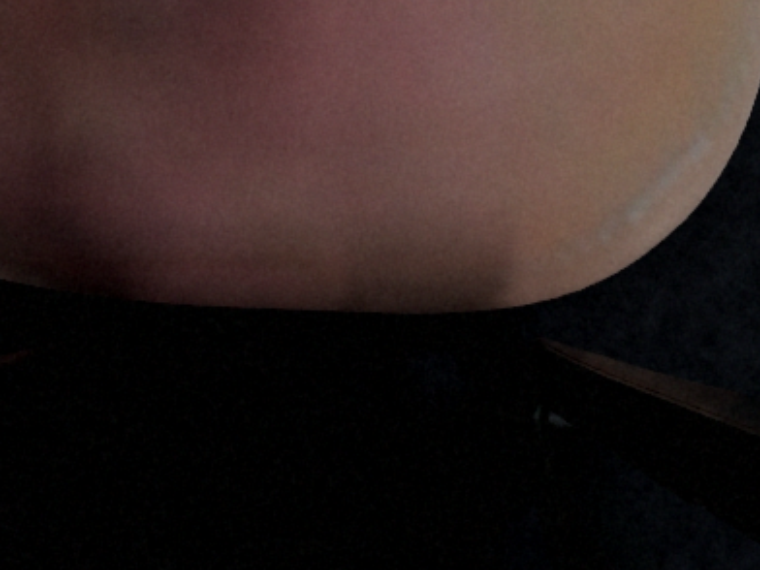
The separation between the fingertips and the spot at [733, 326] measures 8.0 centimeters.
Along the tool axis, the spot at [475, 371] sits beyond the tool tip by 0.5 centimeters.
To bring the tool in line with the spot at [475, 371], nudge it right.
